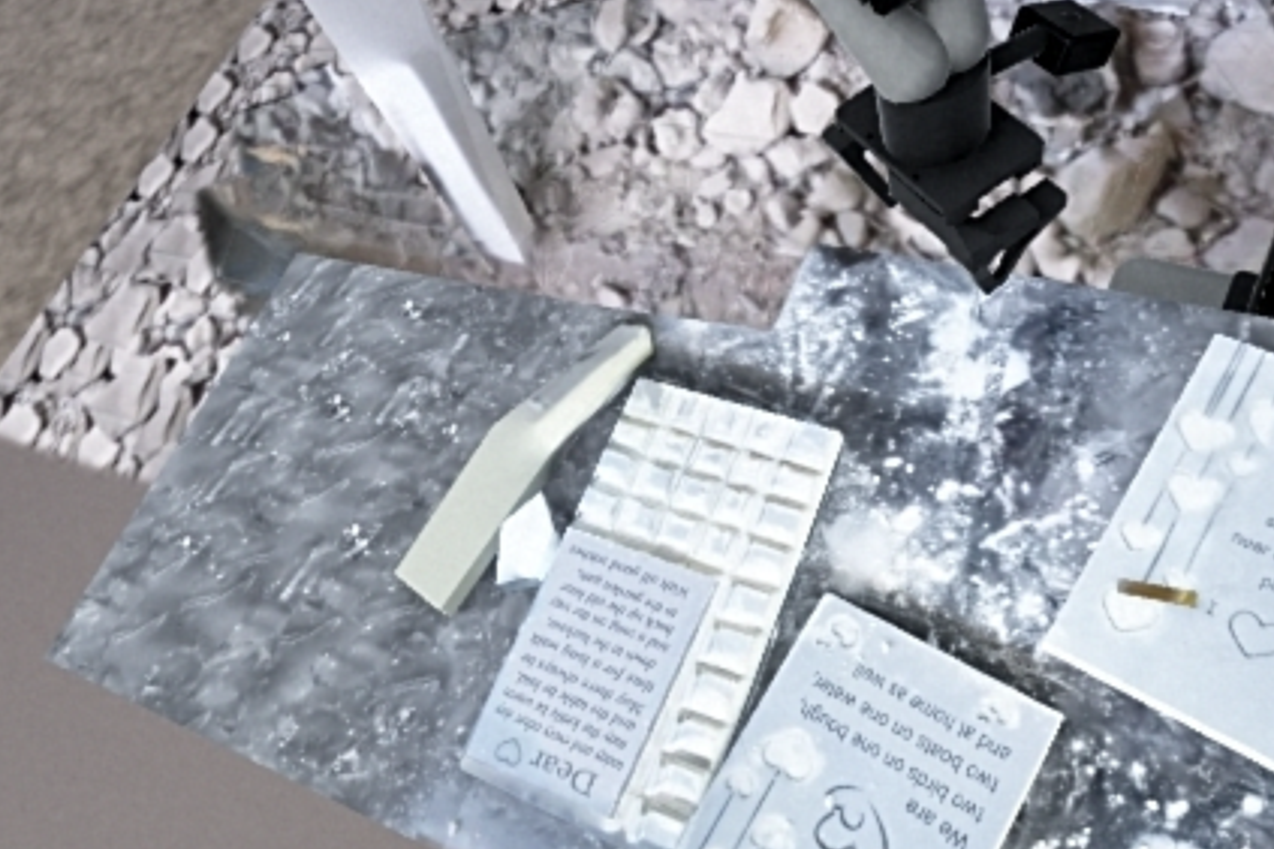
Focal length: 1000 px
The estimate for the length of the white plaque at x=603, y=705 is 29.8 centimeters.
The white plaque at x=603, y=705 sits 63.3 centimeters from the camera.
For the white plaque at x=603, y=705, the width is 16.4 centimeters.
